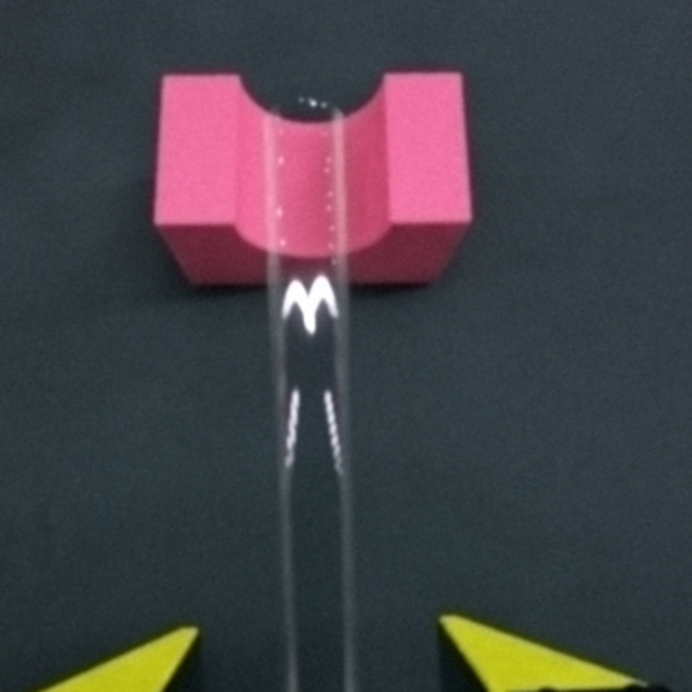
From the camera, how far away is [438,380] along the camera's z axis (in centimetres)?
16.2

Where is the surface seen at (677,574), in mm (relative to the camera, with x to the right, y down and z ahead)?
(92, 64, 150)

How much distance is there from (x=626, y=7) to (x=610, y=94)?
0.121 feet

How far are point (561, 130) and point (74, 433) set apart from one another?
18.4cm

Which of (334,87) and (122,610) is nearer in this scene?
(122,610)

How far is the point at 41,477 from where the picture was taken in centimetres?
14.7

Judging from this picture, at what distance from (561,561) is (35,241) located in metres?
0.186

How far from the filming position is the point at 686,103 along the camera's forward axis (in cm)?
19.3

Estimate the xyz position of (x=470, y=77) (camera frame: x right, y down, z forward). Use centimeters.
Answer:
(4.2, -9.1, 19.1)

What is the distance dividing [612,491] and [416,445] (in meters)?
0.058

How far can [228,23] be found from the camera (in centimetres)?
19.3

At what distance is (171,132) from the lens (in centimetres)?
13.6

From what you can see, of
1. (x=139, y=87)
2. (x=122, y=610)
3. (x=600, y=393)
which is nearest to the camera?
(x=122, y=610)

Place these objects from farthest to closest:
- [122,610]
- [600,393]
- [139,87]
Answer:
[139,87], [600,393], [122,610]

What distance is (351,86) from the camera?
188 mm

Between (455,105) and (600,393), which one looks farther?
(600,393)

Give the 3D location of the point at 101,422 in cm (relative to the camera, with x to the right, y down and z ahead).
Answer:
(-7.3, 2.3, 15.2)

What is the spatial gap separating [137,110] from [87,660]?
0.172 metres

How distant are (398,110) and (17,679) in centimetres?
18.1

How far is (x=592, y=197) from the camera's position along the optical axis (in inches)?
7.14

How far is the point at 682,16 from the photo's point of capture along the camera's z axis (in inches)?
7.98

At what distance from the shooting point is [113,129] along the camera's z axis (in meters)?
0.179
